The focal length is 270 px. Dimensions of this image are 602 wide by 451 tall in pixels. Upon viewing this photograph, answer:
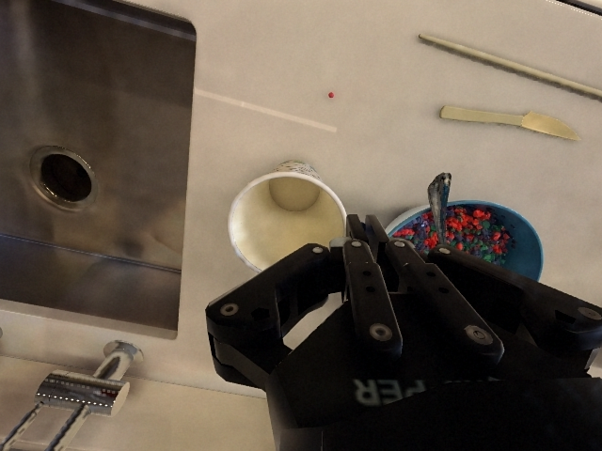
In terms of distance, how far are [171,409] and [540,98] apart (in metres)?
0.606

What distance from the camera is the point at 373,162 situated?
0.949 ft

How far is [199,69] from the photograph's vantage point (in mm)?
259

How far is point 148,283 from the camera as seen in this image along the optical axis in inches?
20.00

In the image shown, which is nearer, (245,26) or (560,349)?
(560,349)

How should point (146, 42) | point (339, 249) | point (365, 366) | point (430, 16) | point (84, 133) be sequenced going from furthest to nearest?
1. point (84, 133)
2. point (146, 42)
3. point (430, 16)
4. point (339, 249)
5. point (365, 366)

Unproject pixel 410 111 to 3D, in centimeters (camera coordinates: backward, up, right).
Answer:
(-26.7, 11.3, 10.9)

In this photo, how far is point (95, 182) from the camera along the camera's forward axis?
1.619 ft

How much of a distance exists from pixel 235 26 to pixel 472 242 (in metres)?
0.308

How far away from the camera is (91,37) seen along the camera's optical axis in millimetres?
389

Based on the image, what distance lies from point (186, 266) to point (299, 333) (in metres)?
0.183

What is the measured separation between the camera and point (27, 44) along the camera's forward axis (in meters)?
0.398

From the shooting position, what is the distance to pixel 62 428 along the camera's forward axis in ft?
1.068

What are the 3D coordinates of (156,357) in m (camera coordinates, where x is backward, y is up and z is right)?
(-0.429, -0.204, -0.221)

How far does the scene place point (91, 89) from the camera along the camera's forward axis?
1.383ft

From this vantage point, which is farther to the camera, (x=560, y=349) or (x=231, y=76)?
(x=231, y=76)

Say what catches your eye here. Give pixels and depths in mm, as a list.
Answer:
- blue bowl (514, 260): 284 mm
- thin beige rod (481, 55): 240 mm
- knife (548, 126): 265 mm
- spoon (436, 207): 229 mm

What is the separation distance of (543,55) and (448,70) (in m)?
0.084
